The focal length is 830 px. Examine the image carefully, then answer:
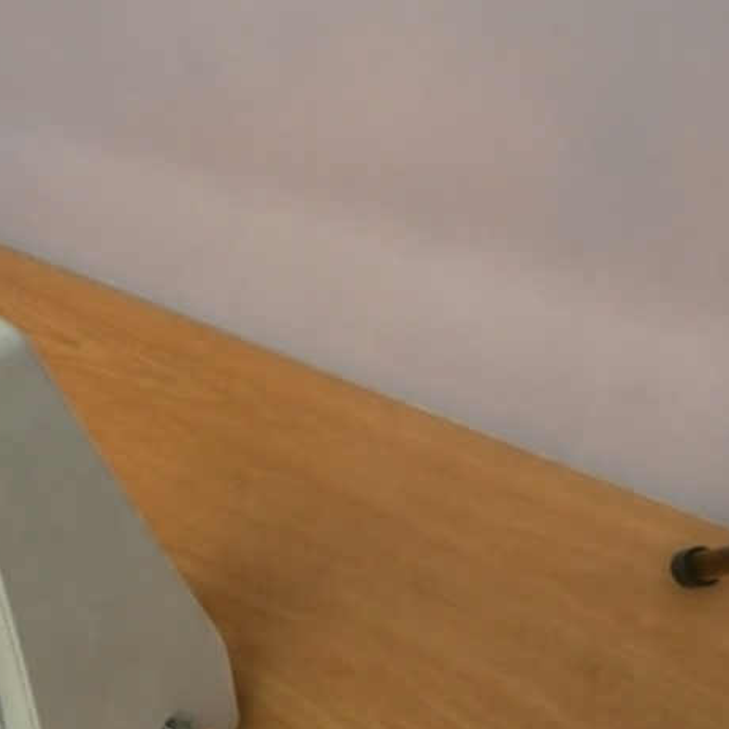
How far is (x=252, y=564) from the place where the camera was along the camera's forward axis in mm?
400

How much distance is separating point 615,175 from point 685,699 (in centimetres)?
22.7

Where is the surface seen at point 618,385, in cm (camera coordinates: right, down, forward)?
(13.1, 1.1, 43.1)

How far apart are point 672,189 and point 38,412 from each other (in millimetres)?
282

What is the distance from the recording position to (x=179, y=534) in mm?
416

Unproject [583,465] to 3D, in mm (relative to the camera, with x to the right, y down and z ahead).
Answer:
(123, 57, 468)

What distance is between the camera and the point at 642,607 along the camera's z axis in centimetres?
38.1

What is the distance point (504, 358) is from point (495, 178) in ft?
0.337

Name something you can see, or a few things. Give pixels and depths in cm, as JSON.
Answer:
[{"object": "white metronome", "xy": [27, 712], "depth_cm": 23.1}]

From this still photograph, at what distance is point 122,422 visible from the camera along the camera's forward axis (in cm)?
48.9

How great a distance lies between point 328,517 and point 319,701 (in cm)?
10.5

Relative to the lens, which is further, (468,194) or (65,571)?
(468,194)

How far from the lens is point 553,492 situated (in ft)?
1.455

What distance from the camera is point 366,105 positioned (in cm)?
43.4

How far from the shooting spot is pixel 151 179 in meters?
0.555

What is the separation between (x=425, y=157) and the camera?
43.0cm

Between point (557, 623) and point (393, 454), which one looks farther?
point (393, 454)

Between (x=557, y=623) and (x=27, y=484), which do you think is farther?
(x=557, y=623)
